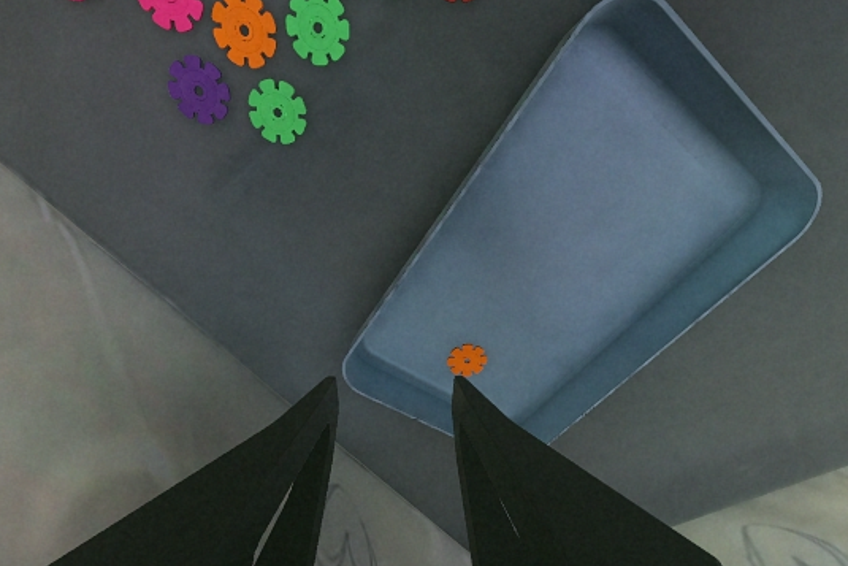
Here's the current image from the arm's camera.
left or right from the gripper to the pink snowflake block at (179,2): Left.
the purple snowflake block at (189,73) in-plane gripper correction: 111 millimetres to the left, 101 millimetres up.
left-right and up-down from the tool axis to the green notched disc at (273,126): 71 millimetres to the left, 75 millimetres up.
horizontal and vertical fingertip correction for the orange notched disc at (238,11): 79 millimetres to the left, 127 millimetres up.
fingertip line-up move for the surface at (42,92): 195 millimetres to the left, 92 millimetres up.
